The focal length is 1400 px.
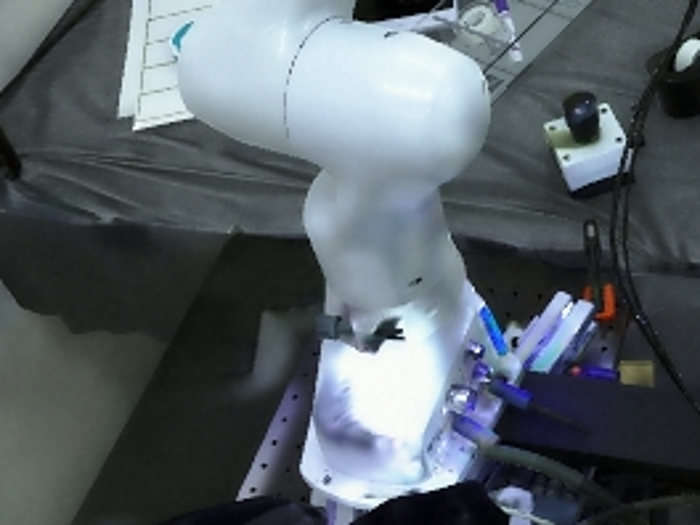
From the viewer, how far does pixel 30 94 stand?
1.818m

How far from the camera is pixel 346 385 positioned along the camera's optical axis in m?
1.176

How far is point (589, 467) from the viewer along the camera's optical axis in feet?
3.967

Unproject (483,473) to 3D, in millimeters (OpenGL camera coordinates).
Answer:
(115, -180, -1219)

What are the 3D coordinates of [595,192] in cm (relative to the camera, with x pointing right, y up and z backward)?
(25.5, 7.2, -144.5)

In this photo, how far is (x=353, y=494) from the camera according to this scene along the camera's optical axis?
119.8 centimetres

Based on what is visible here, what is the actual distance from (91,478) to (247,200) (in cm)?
71.8

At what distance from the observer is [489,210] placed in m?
1.455

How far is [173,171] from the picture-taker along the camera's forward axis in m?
1.644

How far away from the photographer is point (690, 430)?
3.812ft

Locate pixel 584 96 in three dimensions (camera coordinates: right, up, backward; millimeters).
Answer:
(237, 167, -1400)

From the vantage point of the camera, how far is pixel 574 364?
1.278 meters

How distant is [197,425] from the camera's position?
1395 mm
